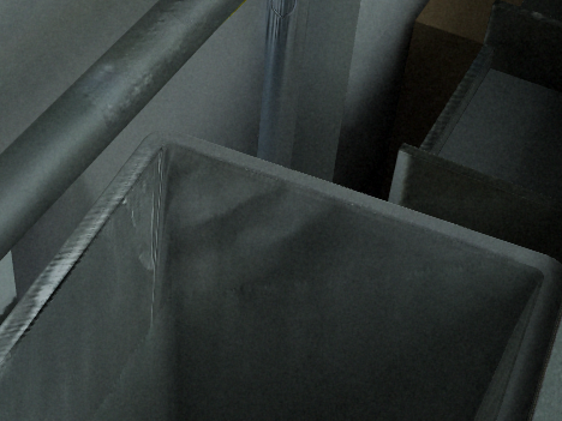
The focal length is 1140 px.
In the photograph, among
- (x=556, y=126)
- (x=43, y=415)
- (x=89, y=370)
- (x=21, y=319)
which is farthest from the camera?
(x=556, y=126)

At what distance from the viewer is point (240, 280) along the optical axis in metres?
1.017

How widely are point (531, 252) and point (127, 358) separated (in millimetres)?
363

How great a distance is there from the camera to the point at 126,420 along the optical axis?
105.5cm

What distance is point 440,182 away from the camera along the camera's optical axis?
98.4 cm

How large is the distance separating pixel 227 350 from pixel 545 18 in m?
0.452

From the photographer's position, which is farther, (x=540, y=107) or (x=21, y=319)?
(x=540, y=107)

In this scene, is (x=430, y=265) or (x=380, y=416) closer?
(x=430, y=265)

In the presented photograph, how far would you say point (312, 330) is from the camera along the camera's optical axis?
1.022 m

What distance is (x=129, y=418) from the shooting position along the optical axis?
1.060 metres

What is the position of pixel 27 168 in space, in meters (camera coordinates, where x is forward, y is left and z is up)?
(0.630, 0.141, 0.023)

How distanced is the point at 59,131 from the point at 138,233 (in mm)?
299

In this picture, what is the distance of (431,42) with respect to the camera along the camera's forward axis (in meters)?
1.622

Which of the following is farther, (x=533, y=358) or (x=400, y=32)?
(x=400, y=32)

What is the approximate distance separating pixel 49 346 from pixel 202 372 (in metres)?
0.299

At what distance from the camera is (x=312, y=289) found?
0.990m

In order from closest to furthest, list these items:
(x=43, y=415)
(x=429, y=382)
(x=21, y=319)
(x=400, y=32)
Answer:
(x=21, y=319) < (x=43, y=415) < (x=429, y=382) < (x=400, y=32)

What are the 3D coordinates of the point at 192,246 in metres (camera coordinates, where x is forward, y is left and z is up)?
(1.013, 0.078, -0.032)

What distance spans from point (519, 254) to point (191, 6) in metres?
0.329

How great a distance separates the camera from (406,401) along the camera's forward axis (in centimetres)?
103.3

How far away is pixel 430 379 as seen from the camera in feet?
3.288

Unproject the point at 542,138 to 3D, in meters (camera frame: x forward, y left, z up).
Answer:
(1.122, -0.254, 0.070)

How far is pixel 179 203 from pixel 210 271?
76mm
